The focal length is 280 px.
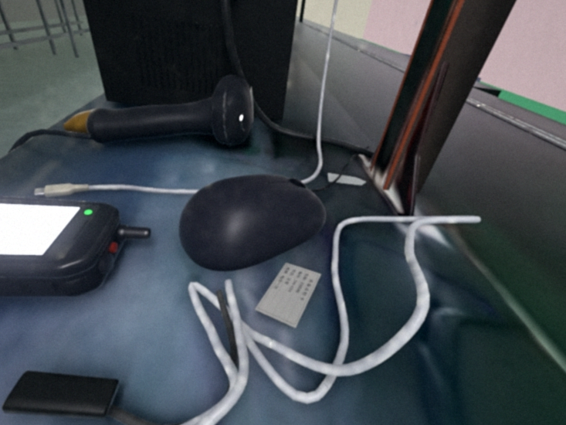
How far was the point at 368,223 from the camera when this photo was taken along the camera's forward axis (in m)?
0.242

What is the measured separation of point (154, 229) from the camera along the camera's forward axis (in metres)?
0.202

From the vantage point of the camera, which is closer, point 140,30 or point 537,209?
point 537,209

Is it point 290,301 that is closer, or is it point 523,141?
point 290,301

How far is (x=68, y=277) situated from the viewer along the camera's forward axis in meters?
0.140

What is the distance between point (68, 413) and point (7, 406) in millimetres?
19

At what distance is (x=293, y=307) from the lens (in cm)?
15.4

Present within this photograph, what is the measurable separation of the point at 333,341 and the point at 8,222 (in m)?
0.187

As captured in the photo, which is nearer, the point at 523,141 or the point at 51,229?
the point at 51,229

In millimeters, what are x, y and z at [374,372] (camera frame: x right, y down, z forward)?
(46, 81, 140)

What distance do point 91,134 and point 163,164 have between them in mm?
69

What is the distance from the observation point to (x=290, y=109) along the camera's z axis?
0.481 metres

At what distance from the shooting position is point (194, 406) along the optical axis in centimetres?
11.9

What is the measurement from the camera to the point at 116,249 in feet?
0.547

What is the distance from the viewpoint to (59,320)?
5.57 inches

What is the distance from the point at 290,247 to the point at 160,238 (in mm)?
91

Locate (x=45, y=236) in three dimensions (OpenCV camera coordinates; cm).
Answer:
(-12.4, 1.2, 14.8)
